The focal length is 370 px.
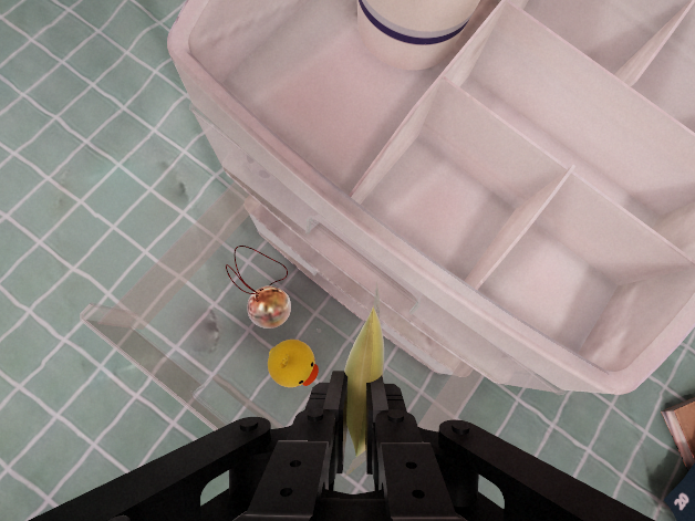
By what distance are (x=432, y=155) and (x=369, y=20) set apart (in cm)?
6.6

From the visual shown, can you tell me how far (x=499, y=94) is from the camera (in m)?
0.186

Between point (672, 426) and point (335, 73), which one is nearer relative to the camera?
point (335, 73)

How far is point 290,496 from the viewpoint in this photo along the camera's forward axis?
70 mm

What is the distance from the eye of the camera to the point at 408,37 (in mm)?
168

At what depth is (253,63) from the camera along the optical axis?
0.185 metres

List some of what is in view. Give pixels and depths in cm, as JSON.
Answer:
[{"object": "shiny round bell", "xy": [265, 300], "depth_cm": 24.8}, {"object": "round yellow rubber chick", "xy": [299, 368], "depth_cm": 23.6}, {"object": "yellow candy packet", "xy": [367, 347], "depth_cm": 14.2}]

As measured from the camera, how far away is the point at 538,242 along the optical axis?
170 mm

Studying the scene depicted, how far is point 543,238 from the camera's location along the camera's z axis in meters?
0.171

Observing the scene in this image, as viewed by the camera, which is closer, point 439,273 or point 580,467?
point 439,273

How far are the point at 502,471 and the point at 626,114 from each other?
5.95 inches

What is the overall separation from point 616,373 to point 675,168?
0.095 m

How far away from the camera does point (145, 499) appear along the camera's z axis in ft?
0.253

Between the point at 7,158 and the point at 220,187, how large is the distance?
195 mm

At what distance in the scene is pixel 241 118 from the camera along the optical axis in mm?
145

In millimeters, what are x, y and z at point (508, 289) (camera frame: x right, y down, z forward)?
(73, 13, 164)

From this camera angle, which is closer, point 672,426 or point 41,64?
point 672,426

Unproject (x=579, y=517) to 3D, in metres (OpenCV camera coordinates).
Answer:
(0.046, 0.051, 0.070)
